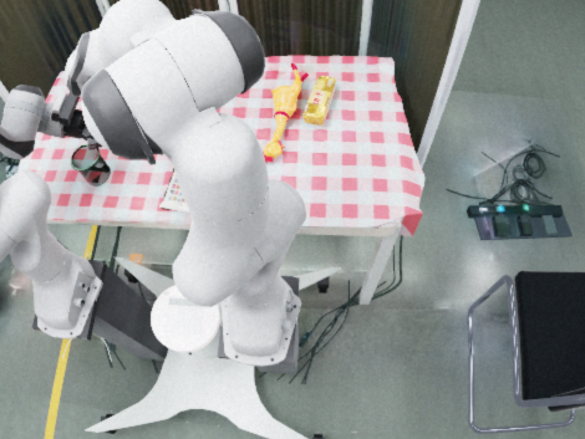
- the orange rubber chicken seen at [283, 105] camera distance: 1244mm
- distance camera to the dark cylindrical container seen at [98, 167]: 1161mm
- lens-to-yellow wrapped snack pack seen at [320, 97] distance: 1270mm
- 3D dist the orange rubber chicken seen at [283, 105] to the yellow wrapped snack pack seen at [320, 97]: 114mm
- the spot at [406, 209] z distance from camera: 1146mm
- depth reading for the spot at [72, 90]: 746mm
